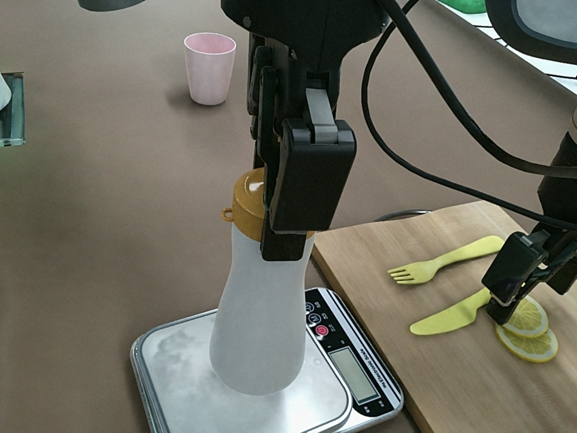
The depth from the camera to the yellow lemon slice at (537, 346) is 510 millimetres.
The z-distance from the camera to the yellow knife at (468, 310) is 532 millimetres.
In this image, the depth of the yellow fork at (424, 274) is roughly 565 millimetres.
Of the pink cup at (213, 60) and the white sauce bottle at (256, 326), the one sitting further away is the pink cup.
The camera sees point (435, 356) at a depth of 490 millimetres.
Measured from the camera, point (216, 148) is 731 millimetres away.
